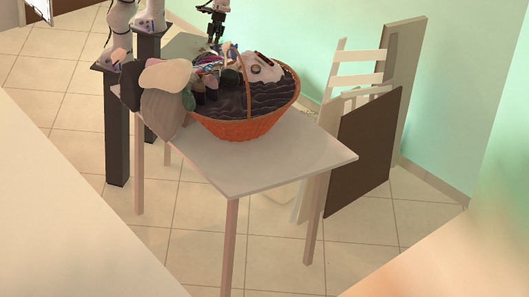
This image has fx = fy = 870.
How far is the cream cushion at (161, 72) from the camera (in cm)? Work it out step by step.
Physical span ≈ 25.2 cm
Opposite edges: (143, 69), (189, 77)
Span in the image = √((189 - 143)² + (77 - 69)²) = 47 px
Distance = focal length × physical span / span in the image = 870 × 25.2 / 47 = 466.5 cm
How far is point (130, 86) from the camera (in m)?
4.540
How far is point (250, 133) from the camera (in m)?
4.426
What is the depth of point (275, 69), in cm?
466.2
